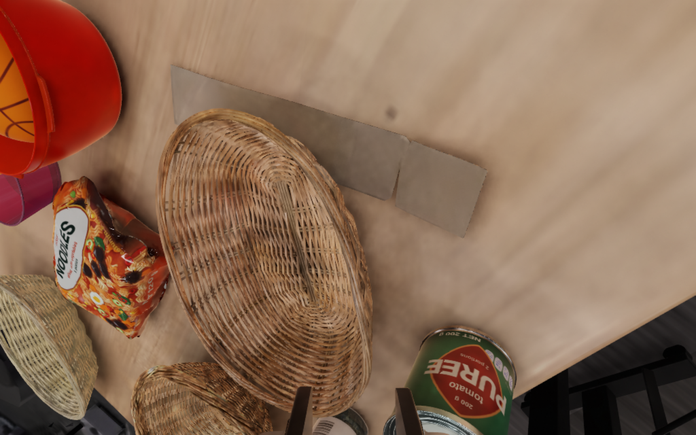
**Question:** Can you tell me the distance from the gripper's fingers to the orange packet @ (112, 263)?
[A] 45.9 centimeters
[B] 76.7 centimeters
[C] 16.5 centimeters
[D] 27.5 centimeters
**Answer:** [D] 27.5 centimeters

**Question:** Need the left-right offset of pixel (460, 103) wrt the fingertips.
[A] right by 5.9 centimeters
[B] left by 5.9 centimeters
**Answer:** [A] right by 5.9 centimeters

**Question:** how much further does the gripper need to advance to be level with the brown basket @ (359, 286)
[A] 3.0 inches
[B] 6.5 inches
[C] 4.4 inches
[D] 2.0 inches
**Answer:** [D] 2.0 inches

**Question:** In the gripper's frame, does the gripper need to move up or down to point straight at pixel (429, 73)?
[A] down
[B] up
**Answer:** [B] up

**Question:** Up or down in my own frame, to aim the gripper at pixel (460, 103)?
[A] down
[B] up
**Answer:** [B] up

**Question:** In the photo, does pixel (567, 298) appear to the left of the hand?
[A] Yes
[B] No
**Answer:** [B] No

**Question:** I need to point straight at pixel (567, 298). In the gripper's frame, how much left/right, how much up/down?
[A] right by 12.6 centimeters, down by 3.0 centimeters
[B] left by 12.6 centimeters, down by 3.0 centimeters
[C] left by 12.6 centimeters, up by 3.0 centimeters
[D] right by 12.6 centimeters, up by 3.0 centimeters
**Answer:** [D] right by 12.6 centimeters, up by 3.0 centimeters

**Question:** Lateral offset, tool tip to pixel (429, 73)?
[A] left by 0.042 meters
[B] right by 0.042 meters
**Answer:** [B] right by 0.042 meters

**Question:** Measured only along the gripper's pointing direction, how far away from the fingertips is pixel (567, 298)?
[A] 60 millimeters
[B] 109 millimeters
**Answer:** [A] 60 millimeters

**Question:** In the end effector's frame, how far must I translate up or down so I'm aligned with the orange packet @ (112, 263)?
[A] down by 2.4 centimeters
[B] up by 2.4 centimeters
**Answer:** [B] up by 2.4 centimeters

